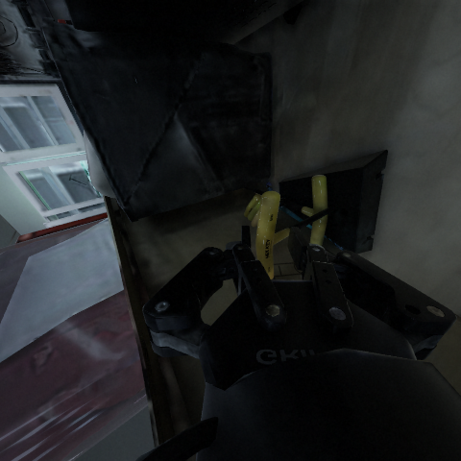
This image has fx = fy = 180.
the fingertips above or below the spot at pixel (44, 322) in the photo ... Above
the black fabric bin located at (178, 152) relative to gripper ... Left by 12.8cm, up by 6.3cm and forward by 17.7cm
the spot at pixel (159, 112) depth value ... 27.5cm
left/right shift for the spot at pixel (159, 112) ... Left by 14.5cm
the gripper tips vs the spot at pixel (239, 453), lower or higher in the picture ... Higher
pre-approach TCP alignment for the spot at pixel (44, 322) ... Left by 31.2cm and down by 15.8cm
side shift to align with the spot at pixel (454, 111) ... Right by 18.9cm
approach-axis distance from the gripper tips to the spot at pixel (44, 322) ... 3.3cm
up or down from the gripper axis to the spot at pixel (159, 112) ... Up
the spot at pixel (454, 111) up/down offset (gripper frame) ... Up by 10.5cm
